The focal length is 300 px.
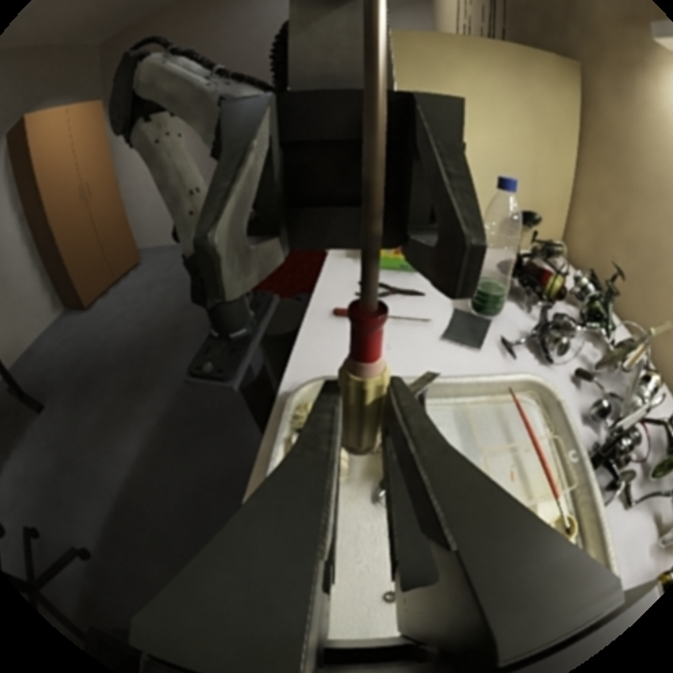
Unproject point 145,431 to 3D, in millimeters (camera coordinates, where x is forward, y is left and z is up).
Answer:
(1146, 877, -464)

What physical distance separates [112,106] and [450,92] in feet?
1.97

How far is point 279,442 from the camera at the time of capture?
280 mm

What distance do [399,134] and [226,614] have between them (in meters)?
0.13

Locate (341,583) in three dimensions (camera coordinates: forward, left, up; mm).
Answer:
(195, -3, -211)

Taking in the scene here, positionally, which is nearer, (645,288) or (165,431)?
(645,288)

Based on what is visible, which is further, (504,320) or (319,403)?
(504,320)

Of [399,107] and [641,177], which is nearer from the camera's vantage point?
[399,107]

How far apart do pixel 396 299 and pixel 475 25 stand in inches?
56.62

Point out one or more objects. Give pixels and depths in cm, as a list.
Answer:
- small black reel (616, 439): 19.1 cm
- red spool reel (546, 280): 41.0 cm

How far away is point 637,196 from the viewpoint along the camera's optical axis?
29.1 centimetres

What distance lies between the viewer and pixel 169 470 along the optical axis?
1007 millimetres

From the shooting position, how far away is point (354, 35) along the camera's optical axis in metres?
0.07

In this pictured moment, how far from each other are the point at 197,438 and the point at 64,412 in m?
0.98

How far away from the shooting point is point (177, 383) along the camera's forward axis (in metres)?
1.38

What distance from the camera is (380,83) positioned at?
0.04m

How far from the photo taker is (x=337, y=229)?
12.0cm

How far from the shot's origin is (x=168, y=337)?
65.91 inches
